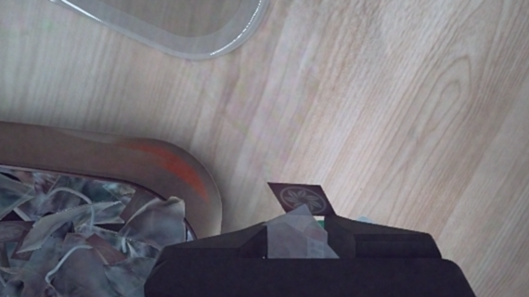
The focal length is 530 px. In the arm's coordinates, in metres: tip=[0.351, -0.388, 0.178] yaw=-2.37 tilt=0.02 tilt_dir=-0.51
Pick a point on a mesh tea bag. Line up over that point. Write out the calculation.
Mesh tea bag: pixel (68, 220)
Where the gripper would land: (297, 148)
Offset right in the picture ≈ -0.109 m
Offset up in the picture ≈ -0.017 m
Picture right, in the arm's axes = (cos(yaw), sin(yaw)) = (cos(-2.37), sin(-2.37)) = (-0.717, -0.697)
Picture up, in the arm's axes = (-sin(yaw), cos(yaw)) = (0.697, -0.717)
Move = offset right × picture right + offset up × picture up = -0.109 × (-0.717, -0.697) + (-0.017) × (0.697, -0.717) = (0.066, 0.088) m
New position = tip + move = (0.351, -0.388) + (0.066, 0.088) = (0.417, -0.300) m
Distance to move = √(0.066² + 0.088²) = 0.110 m
Lined up already (within 0.02 m)? 0.110 ≥ 0.02, so no
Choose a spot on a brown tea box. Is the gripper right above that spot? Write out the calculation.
Brown tea box: pixel (123, 155)
Where the gripper would land: (297, 148)
Offset right in the picture ≈ -0.087 m
Offset up in the picture ≈ 0.007 m
Picture right, in the arm's axes = (cos(yaw), sin(yaw)) = (cos(-2.37), sin(-2.37)) = (-0.717, -0.697)
Picture up, in the arm's axes = (-sin(yaw), cos(yaw)) = (0.697, -0.717)
Move = offset right × picture right + offset up × picture up = -0.087 × (-0.717, -0.697) + 0.007 × (0.697, -0.717) = (0.067, 0.056) m
New position = tip + move = (0.351, -0.388) + (0.067, 0.056) = (0.418, -0.332) m
Distance to move = √(0.067² + 0.056²) = 0.087 m
Lined up (within 0.02 m)? 0.087 ≥ 0.02, so no
